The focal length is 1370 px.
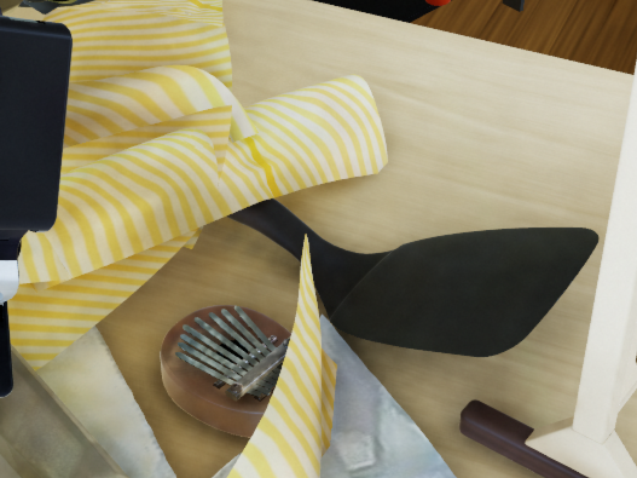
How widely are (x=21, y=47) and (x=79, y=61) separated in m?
0.310

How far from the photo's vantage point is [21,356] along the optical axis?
519 millimetres

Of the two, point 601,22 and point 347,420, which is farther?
point 601,22

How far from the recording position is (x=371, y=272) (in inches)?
24.26

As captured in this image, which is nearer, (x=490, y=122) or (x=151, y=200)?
(x=151, y=200)

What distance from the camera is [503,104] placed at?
732mm

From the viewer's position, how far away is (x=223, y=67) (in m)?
0.642

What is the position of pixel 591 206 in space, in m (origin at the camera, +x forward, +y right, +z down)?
(0.667, 0.133, -0.016)

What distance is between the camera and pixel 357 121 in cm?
68.3

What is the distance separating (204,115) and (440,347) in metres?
0.166

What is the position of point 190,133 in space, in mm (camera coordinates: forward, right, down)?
(622, -58, -48)

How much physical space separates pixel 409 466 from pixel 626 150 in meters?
0.165

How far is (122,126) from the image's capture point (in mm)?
639

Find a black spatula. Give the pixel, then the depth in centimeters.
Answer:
(447, 309), 56.4 centimeters

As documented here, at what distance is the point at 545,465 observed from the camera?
53.1cm

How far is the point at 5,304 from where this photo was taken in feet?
1.319

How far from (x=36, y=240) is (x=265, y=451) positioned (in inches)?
5.28

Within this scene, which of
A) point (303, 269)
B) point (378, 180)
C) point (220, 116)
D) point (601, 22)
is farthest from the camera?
point (601, 22)
